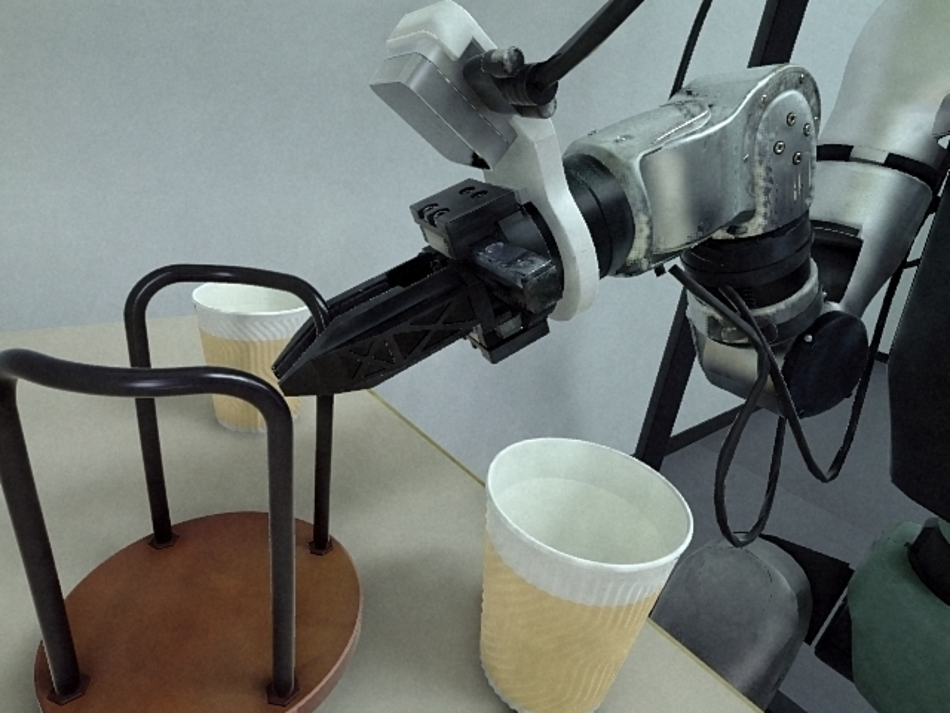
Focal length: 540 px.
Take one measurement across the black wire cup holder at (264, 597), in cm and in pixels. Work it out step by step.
True span ≈ 9.8 cm
Edge pixels: (9, 514), (330, 478)
Span in pixels = sqrt((330 - 9)^2 + (514 - 478)^2) = 323 px
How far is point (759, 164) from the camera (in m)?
0.229
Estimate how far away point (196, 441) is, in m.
0.328
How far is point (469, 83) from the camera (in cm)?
15.8
